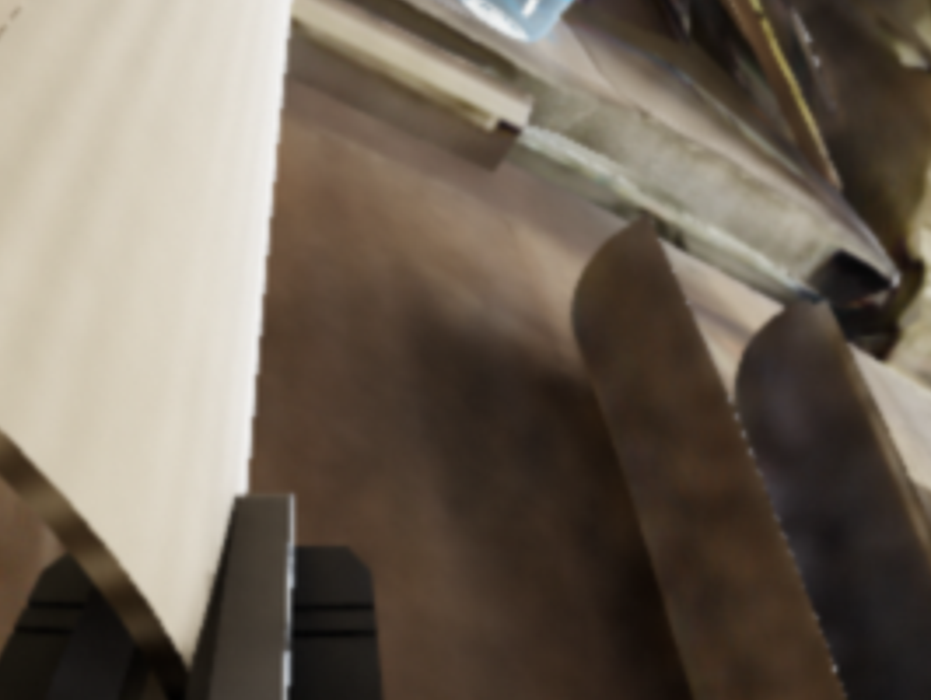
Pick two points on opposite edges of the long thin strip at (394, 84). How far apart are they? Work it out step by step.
True span ≈ 4.6 cm
Edges: (378, 118), (416, 39)
Span in pixels = √((416 - 378)² + (118 - 39)²) = 88 px
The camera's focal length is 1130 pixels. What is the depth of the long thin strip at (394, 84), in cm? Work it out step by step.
Depth = focal length · true span / span in pixels = 1130 · 4.6 / 88 = 59.1 cm
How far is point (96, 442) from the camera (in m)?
0.072
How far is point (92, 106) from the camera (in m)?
0.096
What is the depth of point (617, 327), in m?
0.401
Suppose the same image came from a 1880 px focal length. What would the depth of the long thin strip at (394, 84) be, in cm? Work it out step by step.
Depth = focal length · true span / span in pixels = 1880 · 4.6 / 88 = 98.3 cm
